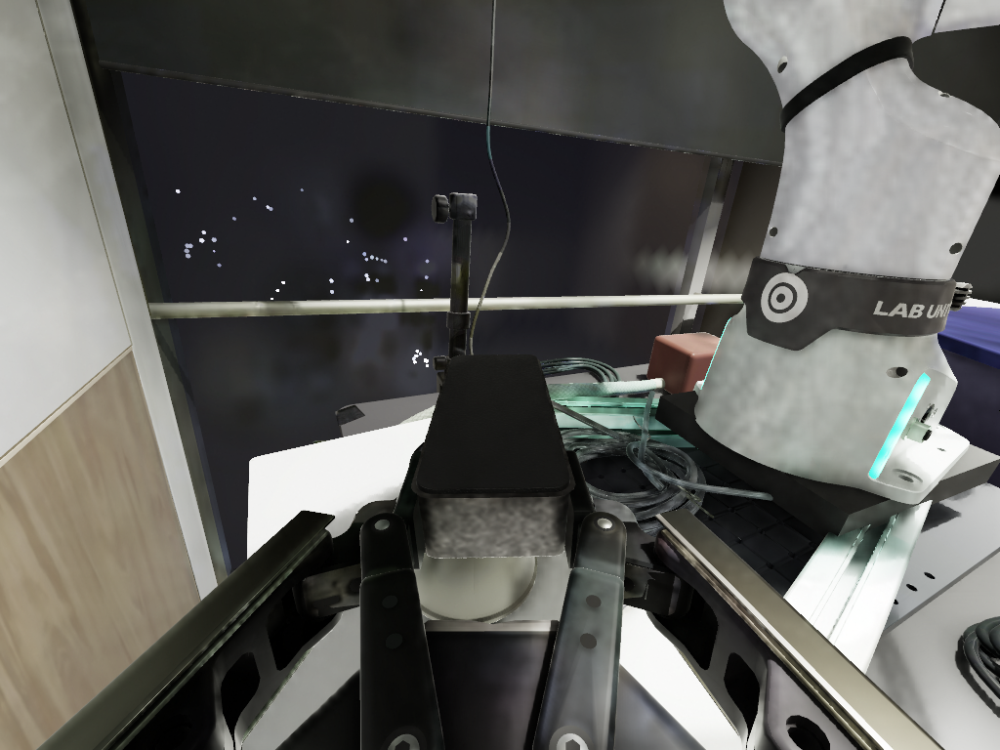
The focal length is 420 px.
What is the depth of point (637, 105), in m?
1.12
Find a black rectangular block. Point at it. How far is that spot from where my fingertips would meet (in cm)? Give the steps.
Where the fingertips would meet: at (494, 467), depth ≈ 16.3 cm
Black rectangular block: at (500, 421), depth ≈ 17.0 cm
Ahead = object depth − fingertip depth = 17.0 − 16.3 = 0.7 cm
Right of the fingertips ≈ 0.2 cm
Down from the fingertips ≈ -1.7 cm
Total distance = √(ahead² + right² + down²) = √(0.7² + 0.2² + (-1.7)²) = 1.8 cm
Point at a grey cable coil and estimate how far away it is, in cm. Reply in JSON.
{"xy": [651, 502], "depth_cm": 32.2}
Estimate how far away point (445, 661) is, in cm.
8.3
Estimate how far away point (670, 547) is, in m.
0.11
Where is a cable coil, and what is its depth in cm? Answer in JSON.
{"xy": [548, 367], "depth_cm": 62.1}
